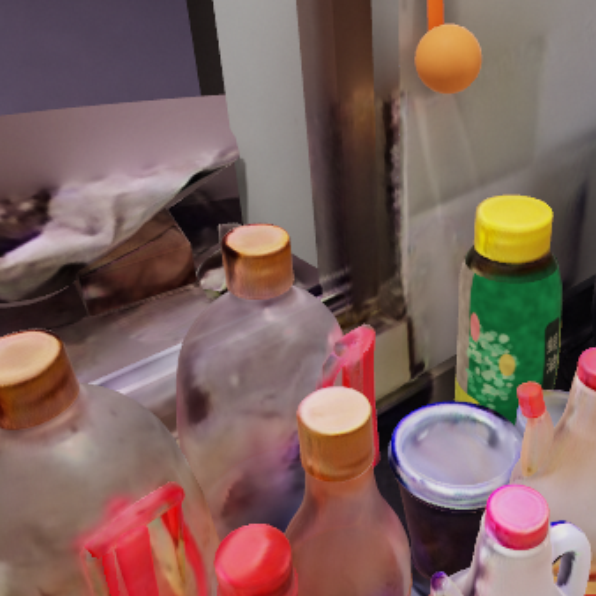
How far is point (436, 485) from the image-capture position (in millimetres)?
470

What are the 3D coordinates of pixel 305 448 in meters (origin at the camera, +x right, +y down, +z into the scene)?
(0.004, 0.064, 0.323)

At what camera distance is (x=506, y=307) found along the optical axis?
1.630ft

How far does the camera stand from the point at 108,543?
1.048ft

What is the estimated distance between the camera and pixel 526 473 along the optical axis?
1.400 ft

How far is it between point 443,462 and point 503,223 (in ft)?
0.554

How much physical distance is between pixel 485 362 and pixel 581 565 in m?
0.207

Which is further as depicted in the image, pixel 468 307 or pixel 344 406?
pixel 468 307

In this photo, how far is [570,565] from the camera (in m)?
0.343

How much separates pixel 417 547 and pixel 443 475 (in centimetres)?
6.5

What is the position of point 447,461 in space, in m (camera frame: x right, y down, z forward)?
(0.103, 0.112, 0.515)

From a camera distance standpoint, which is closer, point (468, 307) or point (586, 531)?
point (586, 531)

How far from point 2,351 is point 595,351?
0.281 metres

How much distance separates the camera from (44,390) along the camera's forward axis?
1.014 feet

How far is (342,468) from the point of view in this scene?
32.0 cm

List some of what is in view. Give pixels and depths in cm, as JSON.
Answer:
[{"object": "orange sphere", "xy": [445, 66], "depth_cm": 49.3}]

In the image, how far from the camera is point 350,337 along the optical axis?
1.332 feet
